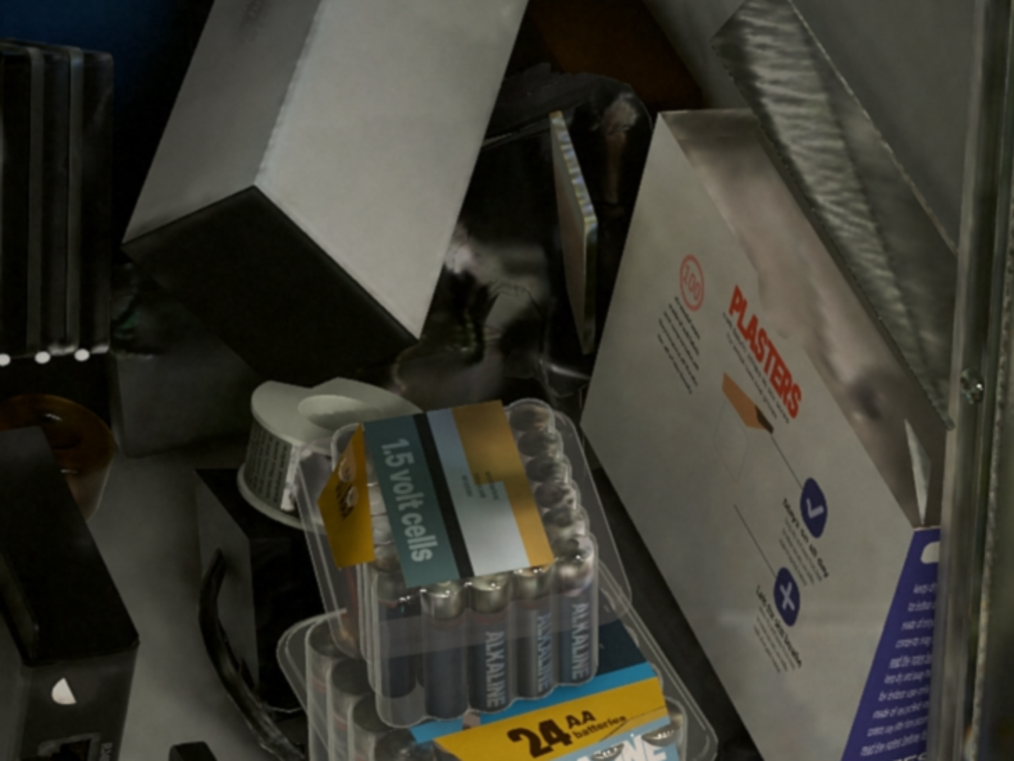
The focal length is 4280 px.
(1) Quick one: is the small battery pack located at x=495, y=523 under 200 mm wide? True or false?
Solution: true
